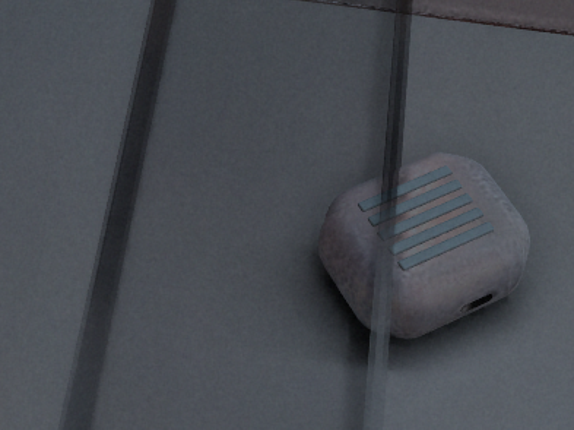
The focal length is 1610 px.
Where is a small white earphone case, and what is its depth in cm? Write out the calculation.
Pixel: (443, 281)
Edges: (457, 318), (466, 157)
Apparent size = sqrt((466 - 457)^2 + (318 - 157)^2) = 161 px
True size ≈ 4.1 cm
Depth = focal length * true size / apparent size = 1610 * 4.1 / 161 = 41.0 cm
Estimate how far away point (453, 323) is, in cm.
40.3
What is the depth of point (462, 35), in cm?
46.7
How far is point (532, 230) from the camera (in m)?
0.42
